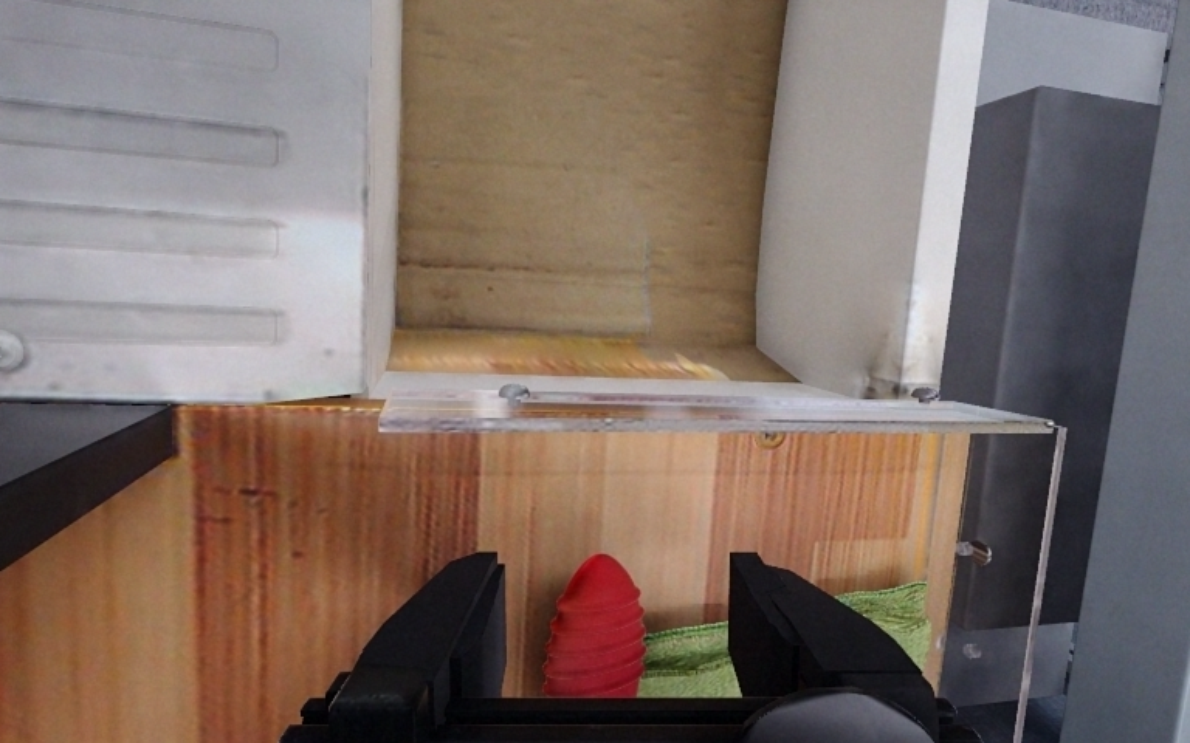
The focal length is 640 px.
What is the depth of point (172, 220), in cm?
12.7
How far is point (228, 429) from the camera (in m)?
0.134
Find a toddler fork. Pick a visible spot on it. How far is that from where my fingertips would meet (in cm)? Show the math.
Where the fingertips would meet: at (618, 606), depth: about 13.7 cm
Toddler fork: at (608, 664), depth: about 14.0 cm
Forward = object depth - fingertip depth = 14.0 - 13.7 = 0.3 cm
Right of the fingertips: about -0.2 cm
Down from the fingertips: about 1.4 cm
Total distance = sqrt(forward^2 + right^2 + down^2) = sqrt(0.3^2 + (-0.2)^2 + 1.4^2) = 1.4 cm
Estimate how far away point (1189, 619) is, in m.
0.220
